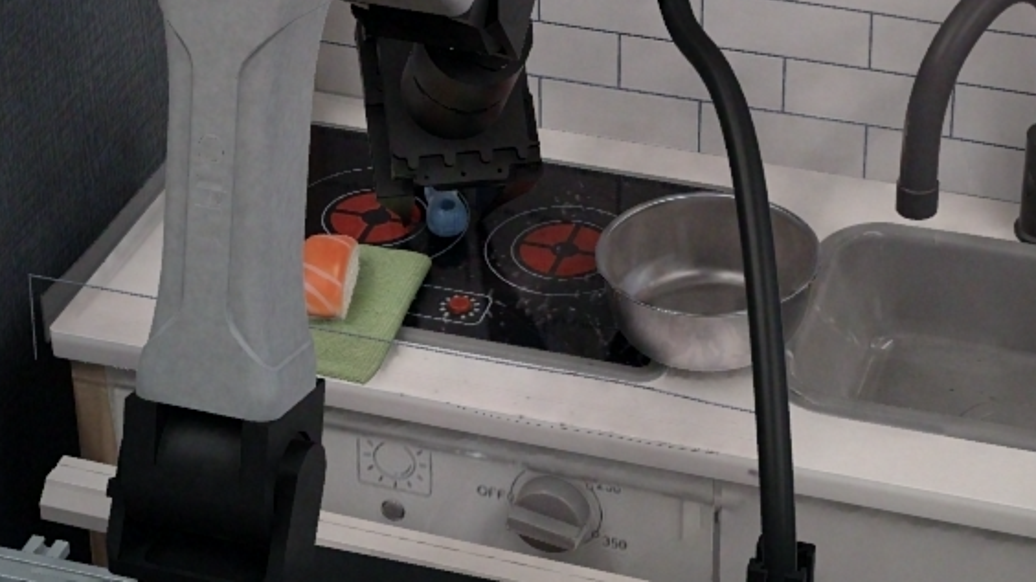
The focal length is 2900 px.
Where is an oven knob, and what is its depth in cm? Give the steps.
Pixel: (553, 518)
Opposite edges: (514, 496), (585, 532)
Size in pixels = sqrt((585 - 514)**2 + (532 - 496)**2) = 80 px
Physical size ~ 4.2 cm
Depth = focal length * physical size / size in pixels = 2900 * 4.2 / 80 = 152.2 cm
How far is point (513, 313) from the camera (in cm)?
157.5
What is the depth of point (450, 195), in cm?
163.9
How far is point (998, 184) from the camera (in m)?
1.68
